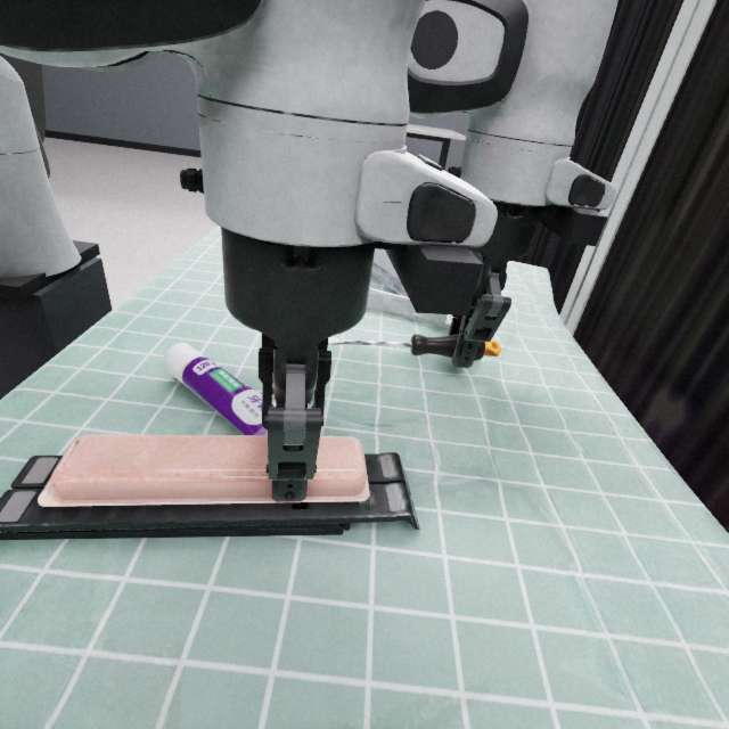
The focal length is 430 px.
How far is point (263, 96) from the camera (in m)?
0.147
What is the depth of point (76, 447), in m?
0.278
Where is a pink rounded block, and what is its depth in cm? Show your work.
Pixel: (170, 466)
Endpoints: (161, 435), (161, 498)
Size in the image = 498 - 435 = 63 px
Real size ≈ 4.3 cm
Depth = focal length × real size / size in the image = 430 × 4.3 / 63 = 29.3 cm
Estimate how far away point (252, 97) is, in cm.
14.8
